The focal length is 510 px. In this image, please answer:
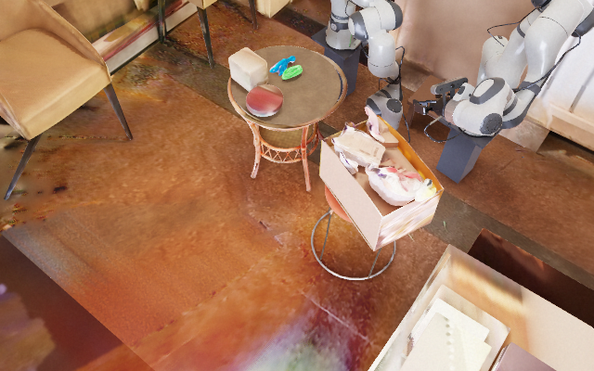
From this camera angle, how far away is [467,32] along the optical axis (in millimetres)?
2371

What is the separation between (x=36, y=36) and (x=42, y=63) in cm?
19.1

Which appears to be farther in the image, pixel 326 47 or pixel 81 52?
pixel 326 47

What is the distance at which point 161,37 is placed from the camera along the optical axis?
3.021m

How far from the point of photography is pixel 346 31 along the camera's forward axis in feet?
7.826

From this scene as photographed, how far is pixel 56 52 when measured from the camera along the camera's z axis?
7.297ft

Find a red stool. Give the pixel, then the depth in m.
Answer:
(337,206), 1.882 m

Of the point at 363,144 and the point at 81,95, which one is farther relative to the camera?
the point at 81,95

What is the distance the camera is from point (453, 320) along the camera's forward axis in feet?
4.250

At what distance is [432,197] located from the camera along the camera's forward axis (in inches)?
65.54

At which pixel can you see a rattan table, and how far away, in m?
(308,99), 2.056 m

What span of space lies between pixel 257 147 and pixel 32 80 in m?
0.982

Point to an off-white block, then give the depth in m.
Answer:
(239, 62), 1.992 m

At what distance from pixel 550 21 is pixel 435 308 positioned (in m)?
0.905

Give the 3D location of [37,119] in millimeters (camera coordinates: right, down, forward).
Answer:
(-1042, -267, 2045)

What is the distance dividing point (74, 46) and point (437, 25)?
167.6 centimetres

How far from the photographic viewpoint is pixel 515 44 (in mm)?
1793

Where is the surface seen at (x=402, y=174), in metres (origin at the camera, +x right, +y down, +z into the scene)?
(0.343, -0.035, 1.657)

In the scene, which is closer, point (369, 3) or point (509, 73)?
point (509, 73)

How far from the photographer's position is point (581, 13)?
4.937 feet

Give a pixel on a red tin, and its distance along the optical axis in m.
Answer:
(268,101), 1.981 m
